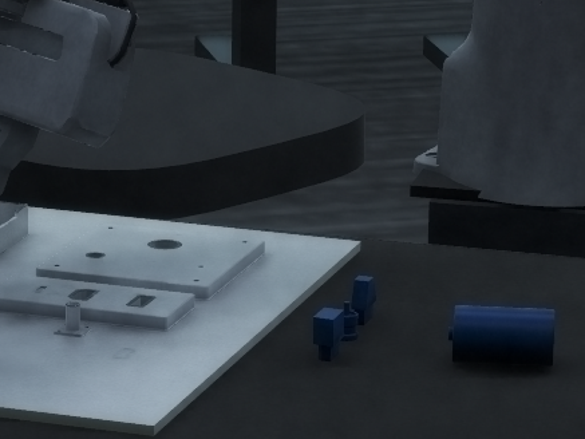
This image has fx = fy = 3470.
Q1. distance from camera to the thick blue cylinder at pixel (489, 341) (metres)? Use a full sentence.
A1. From the lens, the thick blue cylinder at pixel (489, 341) is about 1.98m away.

Q2. distance from camera to the white board at pixel (93, 359) (metres)? Use a full sentence.
A2. From the lens, the white board at pixel (93, 359) is about 1.97m away.

Q3. distance from camera to the spot at (461, 257) (metres)? Use a full sentence.
A3. From the lens, the spot at (461, 257) is about 2.21m away.

Q4. distance from camera to the spot at (372, 258) (metres)? Use a full sentence.
A4. From the lens, the spot at (372, 258) is about 2.20m away.

